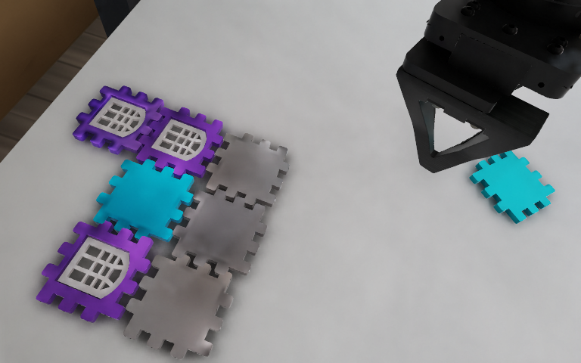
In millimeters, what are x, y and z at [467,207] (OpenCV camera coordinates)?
(130, 19, 271)

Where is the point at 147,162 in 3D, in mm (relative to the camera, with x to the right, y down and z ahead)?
(-97, -13, 249)

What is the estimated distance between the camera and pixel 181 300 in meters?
0.209

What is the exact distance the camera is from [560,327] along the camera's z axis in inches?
9.25

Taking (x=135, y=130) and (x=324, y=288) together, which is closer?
(x=324, y=288)

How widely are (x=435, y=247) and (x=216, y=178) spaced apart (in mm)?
156

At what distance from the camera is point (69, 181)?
0.241m

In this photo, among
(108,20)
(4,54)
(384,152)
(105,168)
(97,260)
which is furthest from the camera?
(4,54)

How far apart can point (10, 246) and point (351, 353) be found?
0.209 m

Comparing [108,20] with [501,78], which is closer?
[501,78]

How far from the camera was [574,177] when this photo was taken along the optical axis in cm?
29.8

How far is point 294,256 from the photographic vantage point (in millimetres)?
236

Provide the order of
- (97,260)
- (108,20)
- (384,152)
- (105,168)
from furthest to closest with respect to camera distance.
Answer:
(108,20)
(384,152)
(105,168)
(97,260)

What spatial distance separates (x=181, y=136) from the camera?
0.869 ft

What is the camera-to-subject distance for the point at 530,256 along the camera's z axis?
25.7 cm

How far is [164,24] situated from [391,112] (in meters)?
0.212

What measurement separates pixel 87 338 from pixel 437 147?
0.888 ft

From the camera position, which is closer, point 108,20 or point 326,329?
point 326,329

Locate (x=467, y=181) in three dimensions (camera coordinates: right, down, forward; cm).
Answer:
(13.6, 0.0, 28.2)

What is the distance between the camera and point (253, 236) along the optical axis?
23.8 cm

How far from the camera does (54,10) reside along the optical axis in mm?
1160

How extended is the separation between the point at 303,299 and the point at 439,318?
3.37 inches

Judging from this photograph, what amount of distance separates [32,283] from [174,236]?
3.16 inches
